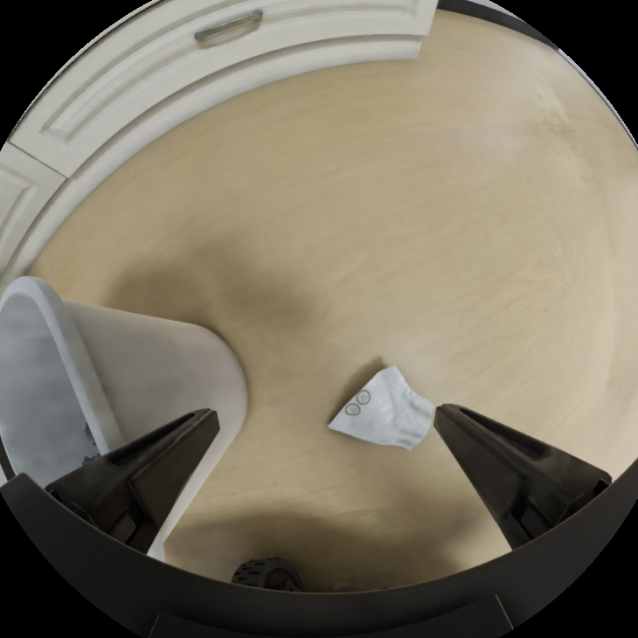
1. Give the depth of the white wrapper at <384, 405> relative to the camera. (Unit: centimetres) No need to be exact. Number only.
26
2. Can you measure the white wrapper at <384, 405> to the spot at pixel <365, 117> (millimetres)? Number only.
436
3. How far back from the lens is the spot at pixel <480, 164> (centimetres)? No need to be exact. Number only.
30
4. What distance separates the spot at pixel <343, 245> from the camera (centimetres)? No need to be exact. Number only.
31
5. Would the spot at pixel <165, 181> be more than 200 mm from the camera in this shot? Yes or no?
yes
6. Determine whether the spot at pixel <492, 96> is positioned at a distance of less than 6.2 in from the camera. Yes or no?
no
